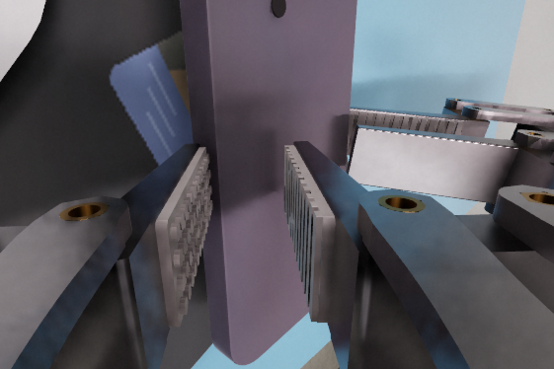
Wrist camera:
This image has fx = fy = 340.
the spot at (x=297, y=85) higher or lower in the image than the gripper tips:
higher
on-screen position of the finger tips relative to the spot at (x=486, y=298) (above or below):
above
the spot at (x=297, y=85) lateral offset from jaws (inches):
0.7 right
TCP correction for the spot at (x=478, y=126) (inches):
4.3 right / 0.3 up
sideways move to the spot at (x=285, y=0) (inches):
0.5 right
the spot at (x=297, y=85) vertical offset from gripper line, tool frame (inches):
1.1 up
